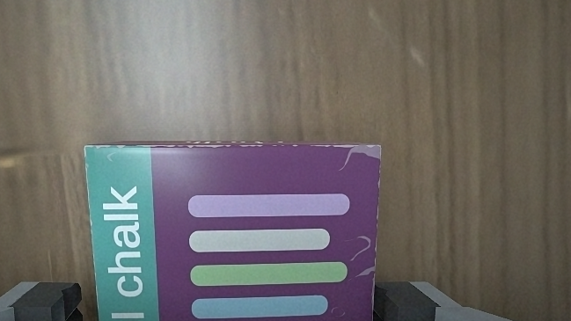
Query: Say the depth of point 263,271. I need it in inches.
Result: around 3.5 in
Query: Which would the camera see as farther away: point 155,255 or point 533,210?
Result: point 533,210
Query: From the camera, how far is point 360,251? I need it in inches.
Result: around 3.7 in
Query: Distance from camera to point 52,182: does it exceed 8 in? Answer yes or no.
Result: no
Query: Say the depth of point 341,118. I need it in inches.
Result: around 4.9 in
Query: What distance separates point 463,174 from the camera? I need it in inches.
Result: around 5.2 in
